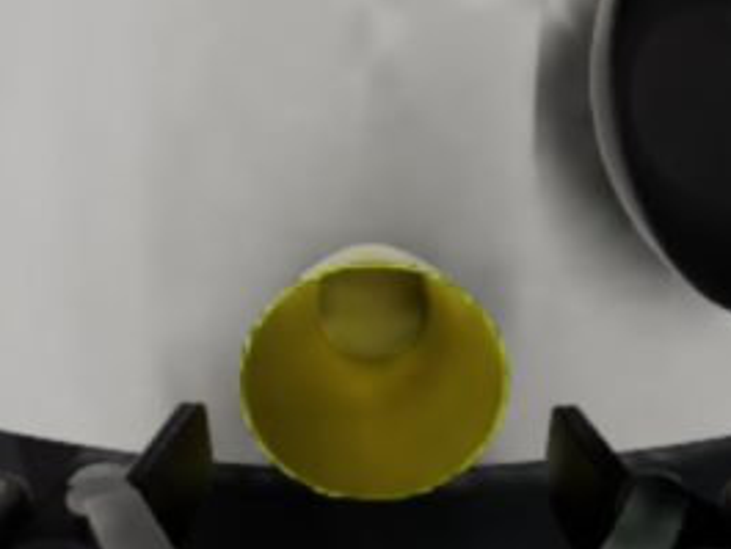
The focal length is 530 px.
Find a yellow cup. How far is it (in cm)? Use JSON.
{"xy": [412, 373], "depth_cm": 20.8}
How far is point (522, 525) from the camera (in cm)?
26.6
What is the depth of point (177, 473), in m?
0.098
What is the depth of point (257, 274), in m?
0.226
